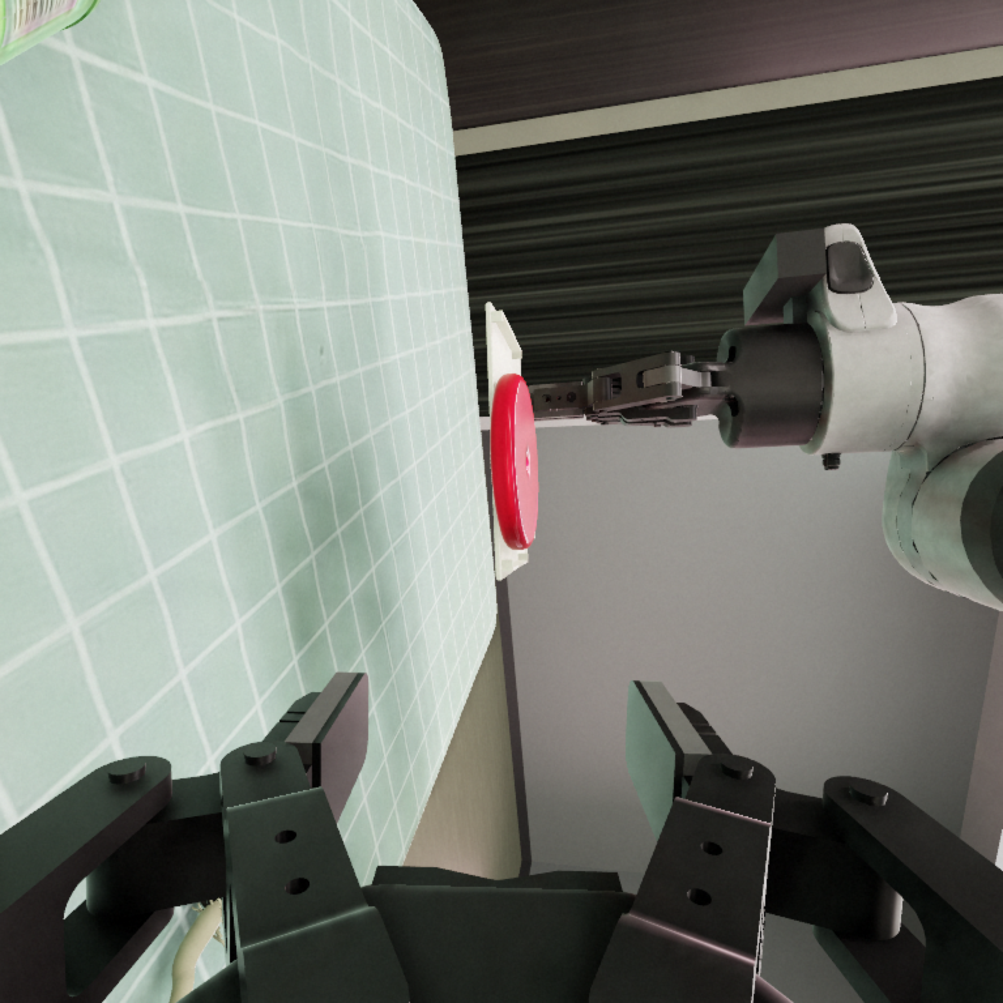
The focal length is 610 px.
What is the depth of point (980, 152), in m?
1.068
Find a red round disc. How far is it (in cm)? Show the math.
Location: (515, 447)
Endpoints: (513, 373), (513, 549)
Apparent size = 549 - 373 = 176 px
Actual size ≈ 9.2 cm
Distance from the camera = focal length · actual size / apparent size = 610 · 9.2 / 176 = 31.9 cm
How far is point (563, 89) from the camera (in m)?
0.998
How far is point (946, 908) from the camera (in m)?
0.072
